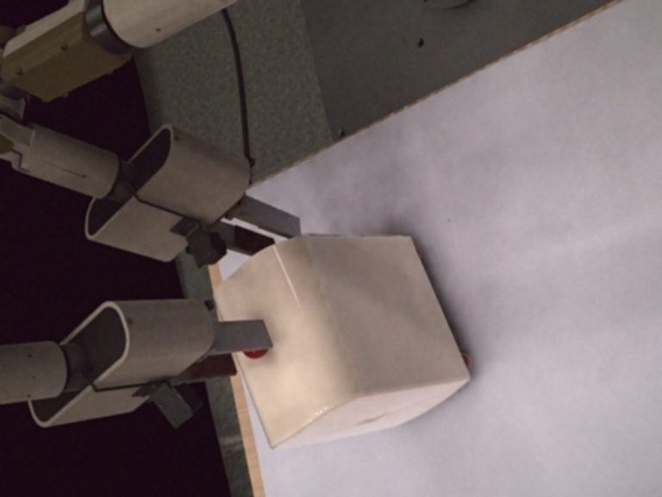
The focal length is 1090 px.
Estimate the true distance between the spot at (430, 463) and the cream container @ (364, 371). 21.0 cm or so.
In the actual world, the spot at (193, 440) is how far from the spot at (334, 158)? About 124.3 cm, straight-line.
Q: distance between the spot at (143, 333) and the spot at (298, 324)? Around 19.2 cm.
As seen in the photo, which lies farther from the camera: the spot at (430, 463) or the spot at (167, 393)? That's the spot at (430, 463).
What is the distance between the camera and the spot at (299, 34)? Close to 215.7 cm.
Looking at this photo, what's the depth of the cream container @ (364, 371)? I'd say 95.8 cm.
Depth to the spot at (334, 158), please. Roughly 120.8 cm.
